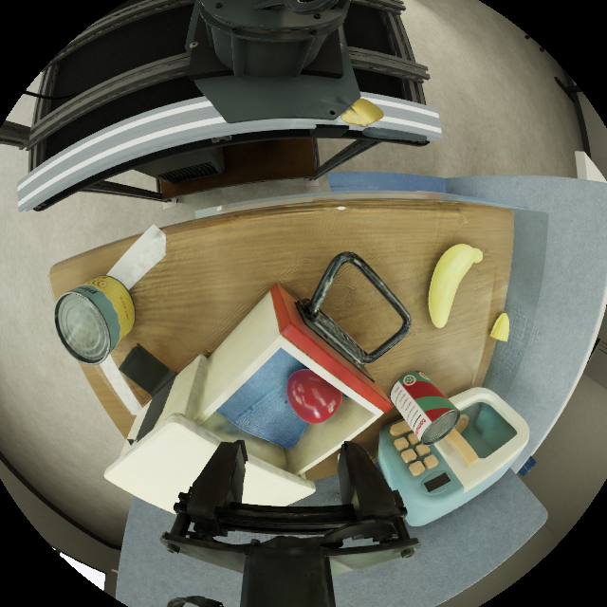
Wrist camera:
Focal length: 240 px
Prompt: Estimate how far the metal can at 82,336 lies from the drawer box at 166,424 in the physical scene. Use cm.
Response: 10.9 centimetres.

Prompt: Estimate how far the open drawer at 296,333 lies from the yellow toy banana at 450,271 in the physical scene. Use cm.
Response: 17.6 centimetres.

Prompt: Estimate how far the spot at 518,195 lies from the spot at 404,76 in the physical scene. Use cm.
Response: 26.1 centimetres.

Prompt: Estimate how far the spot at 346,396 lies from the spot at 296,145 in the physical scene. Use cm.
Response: 66.4 centimetres.

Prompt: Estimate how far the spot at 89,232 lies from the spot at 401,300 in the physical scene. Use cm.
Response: 107.2 centimetres.

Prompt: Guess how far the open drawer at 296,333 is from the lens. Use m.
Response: 0.132 metres.

